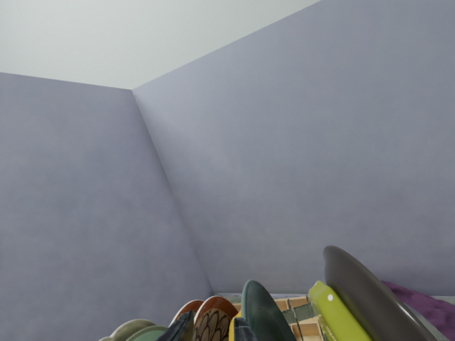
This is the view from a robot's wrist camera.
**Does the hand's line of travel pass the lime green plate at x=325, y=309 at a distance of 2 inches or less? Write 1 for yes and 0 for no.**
0

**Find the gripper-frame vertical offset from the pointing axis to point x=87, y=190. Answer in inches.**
2.8 inches down

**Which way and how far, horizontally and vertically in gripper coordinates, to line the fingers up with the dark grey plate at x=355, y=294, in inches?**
4.2 inches right / 1.8 inches down

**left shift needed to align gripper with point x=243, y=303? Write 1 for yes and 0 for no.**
0

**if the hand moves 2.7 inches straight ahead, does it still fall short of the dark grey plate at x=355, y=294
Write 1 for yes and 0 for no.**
0

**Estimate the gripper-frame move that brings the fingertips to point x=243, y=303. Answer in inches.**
0.9 inches right / 2.7 inches down / 2.1 inches forward

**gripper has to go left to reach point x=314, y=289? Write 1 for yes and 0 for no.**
0

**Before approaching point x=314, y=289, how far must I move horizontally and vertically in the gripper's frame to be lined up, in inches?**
4.3 inches right / 4.1 inches down

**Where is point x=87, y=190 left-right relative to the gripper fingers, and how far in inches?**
12.1 inches left

